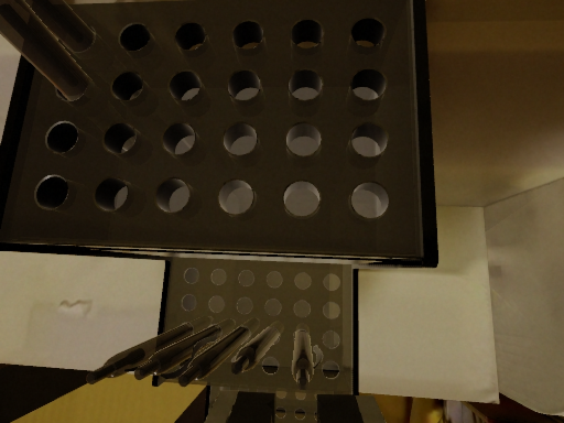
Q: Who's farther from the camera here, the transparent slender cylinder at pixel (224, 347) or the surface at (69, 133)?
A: the transparent slender cylinder at pixel (224, 347)
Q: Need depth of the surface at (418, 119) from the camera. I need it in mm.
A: 91 millimetres
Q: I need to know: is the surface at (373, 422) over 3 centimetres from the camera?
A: yes
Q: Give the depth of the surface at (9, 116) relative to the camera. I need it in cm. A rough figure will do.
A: 10 centimetres
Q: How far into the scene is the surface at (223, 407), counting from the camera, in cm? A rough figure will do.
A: 7 centimetres
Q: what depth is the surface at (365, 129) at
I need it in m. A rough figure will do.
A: 0.10 metres
